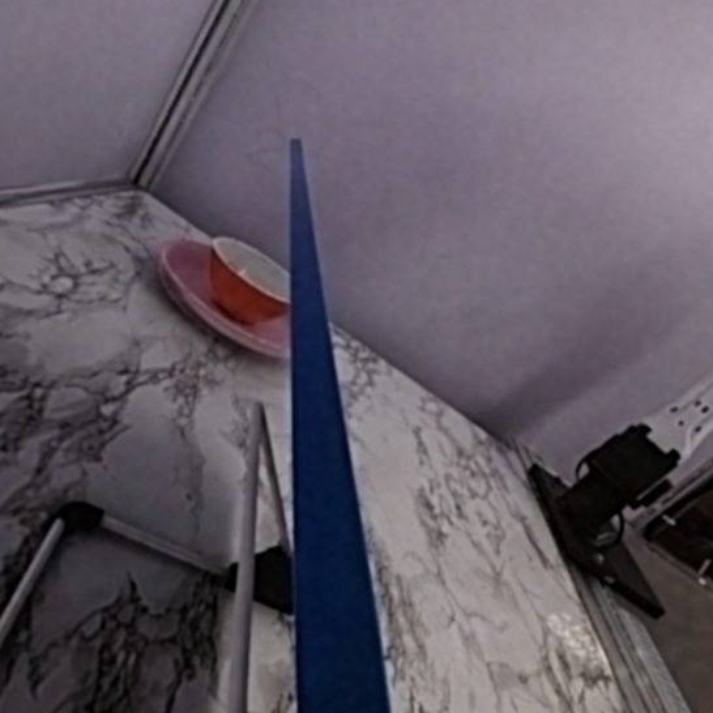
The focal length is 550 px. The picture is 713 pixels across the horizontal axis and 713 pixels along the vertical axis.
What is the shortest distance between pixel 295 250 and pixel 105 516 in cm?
24.1

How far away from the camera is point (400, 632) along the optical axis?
0.367 metres

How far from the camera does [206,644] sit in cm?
26.5

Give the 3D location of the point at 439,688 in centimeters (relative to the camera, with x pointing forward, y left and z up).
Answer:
(34.8, -5.2, -22.0)

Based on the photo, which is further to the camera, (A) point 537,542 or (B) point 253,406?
(A) point 537,542

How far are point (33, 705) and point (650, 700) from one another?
0.558m

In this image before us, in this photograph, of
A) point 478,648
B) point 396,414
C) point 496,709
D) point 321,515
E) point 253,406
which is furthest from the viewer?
point 396,414

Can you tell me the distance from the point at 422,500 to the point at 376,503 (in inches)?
3.12

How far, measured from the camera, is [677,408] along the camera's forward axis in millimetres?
689

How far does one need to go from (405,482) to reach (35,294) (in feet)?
1.242

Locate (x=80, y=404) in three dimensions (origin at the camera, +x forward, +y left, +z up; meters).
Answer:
(0.347, 0.185, -0.034)

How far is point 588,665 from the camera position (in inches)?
19.52

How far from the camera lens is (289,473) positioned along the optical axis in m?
0.437

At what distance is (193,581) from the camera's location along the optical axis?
0.954 ft

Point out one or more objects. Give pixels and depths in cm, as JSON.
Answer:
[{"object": "bowl", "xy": [260, 277], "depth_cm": 65.8}, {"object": "whiteboard stand", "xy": [267, 575], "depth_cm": 29.6}]

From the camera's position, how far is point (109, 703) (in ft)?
0.698

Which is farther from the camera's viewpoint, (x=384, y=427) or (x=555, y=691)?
(x=384, y=427)

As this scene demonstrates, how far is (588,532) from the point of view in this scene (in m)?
0.705
